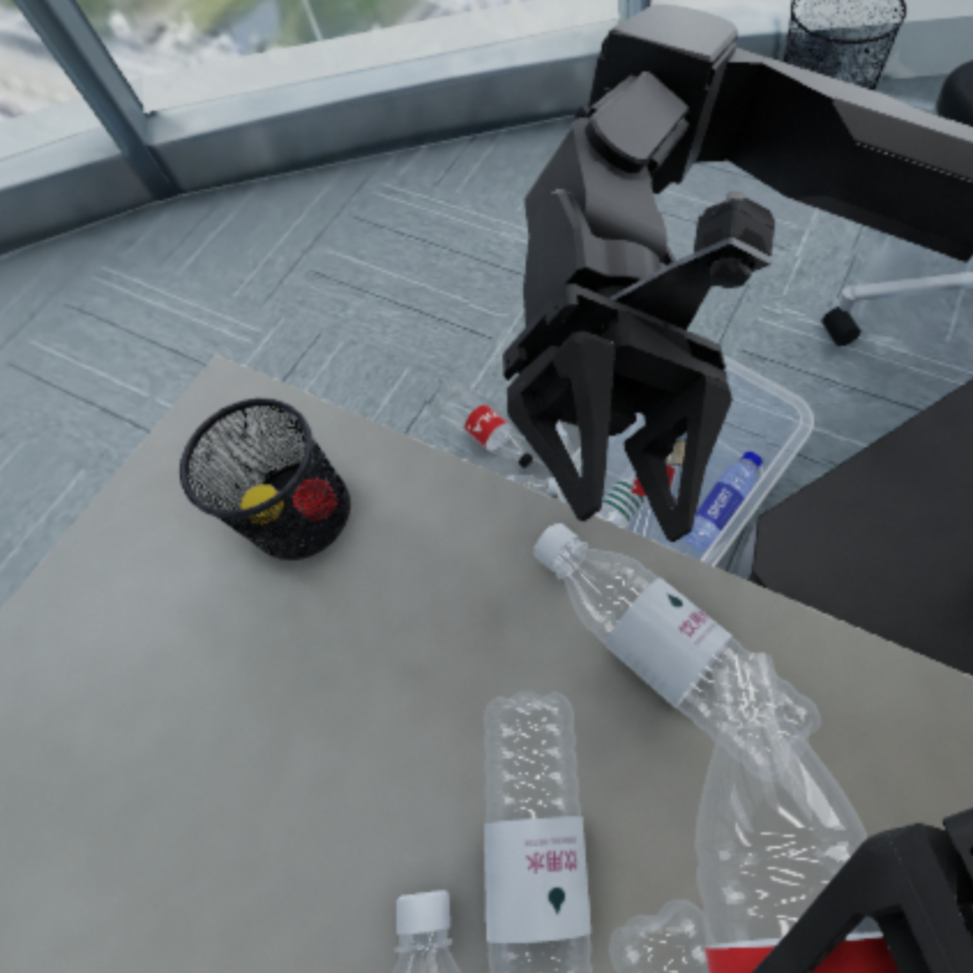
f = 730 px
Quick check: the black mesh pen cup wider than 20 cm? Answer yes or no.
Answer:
no
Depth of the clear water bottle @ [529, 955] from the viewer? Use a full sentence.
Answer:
Judging by eye, the clear water bottle @ [529, 955] is 38 cm from the camera.
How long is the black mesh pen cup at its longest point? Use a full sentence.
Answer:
The maximum extent of the black mesh pen cup is roughly 13 cm.
